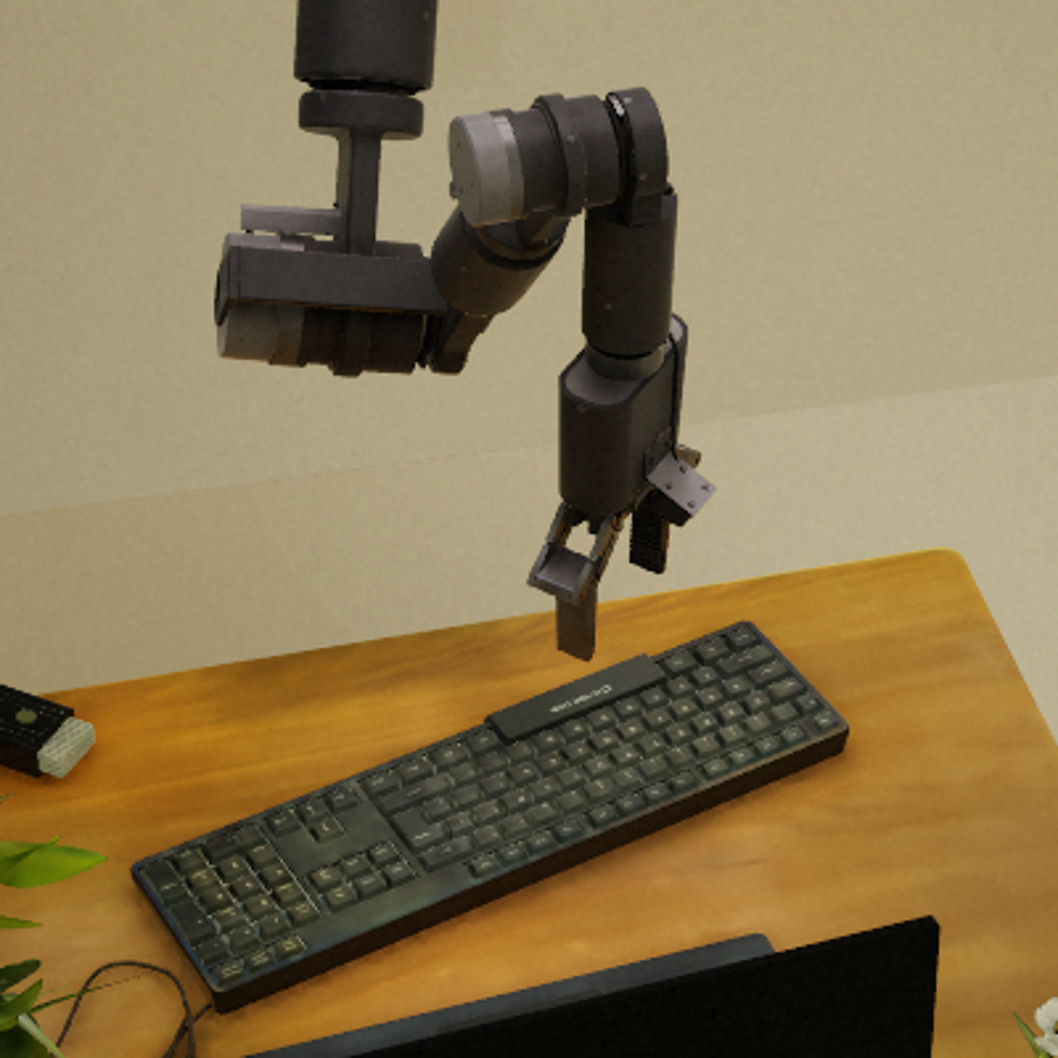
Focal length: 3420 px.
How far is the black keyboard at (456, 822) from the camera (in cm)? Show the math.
Real span ~ 43.1 cm
Opposite edges: (172, 941), (806, 677)
Span in the image = sqrt((806 - 172)**2 + (941 - 677)**2) = 687 px
Depth = focal length * real span / span in the image = 3420 * 43.1 / 687 = 214.6 cm
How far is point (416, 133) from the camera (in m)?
2.01
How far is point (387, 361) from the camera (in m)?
2.01
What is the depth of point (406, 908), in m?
1.98
